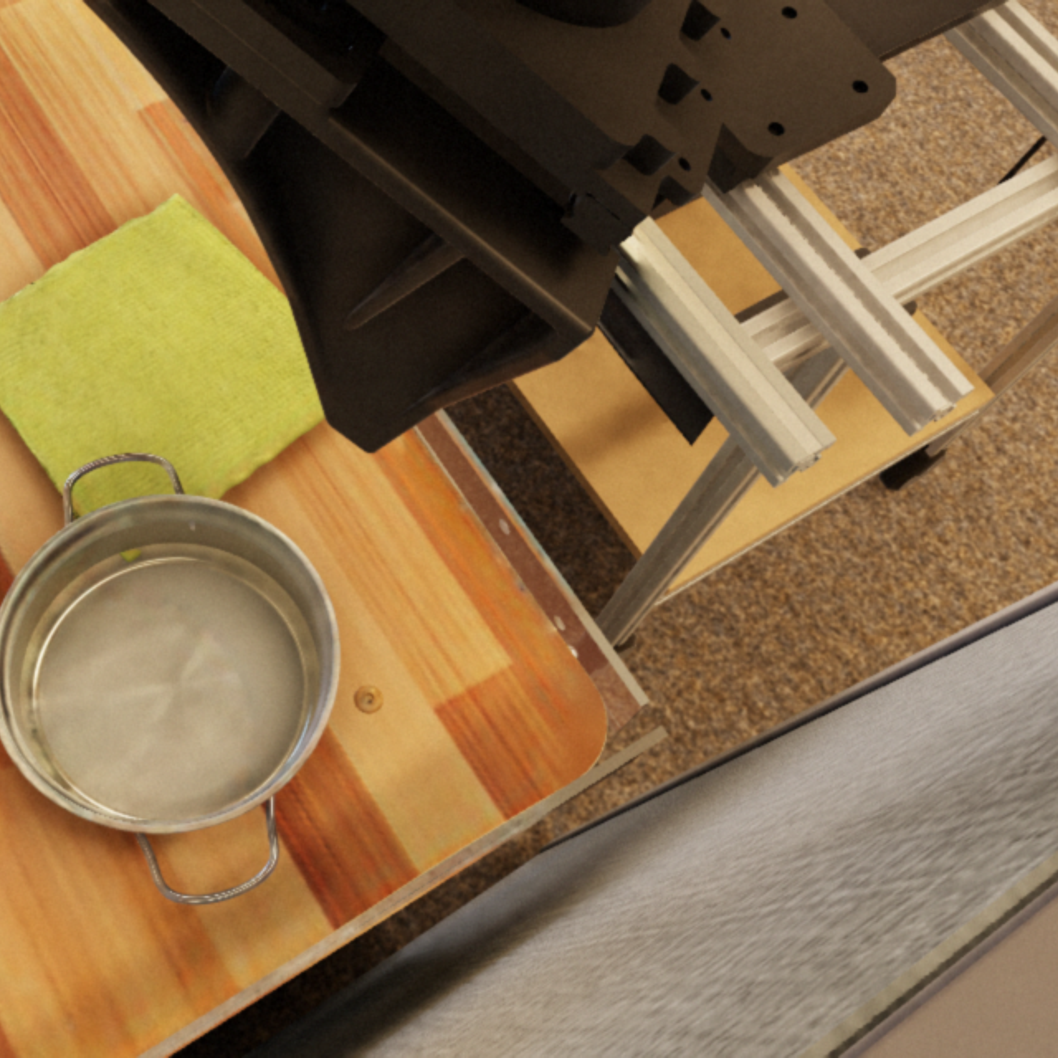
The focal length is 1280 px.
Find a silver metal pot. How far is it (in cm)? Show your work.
Pixel: (93, 645)
Opposite edges: (92, 821), (255, 514)
Apparent size = √((255 - 92)² + (821 - 514)²) = 348 px
Physical size ≈ 9.8 cm
Depth = focal length · physical size / apparent size = 1280 · 9.8 / 348 = 36.0 cm
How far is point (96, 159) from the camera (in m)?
0.461
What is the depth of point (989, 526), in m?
1.020
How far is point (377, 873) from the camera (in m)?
0.365
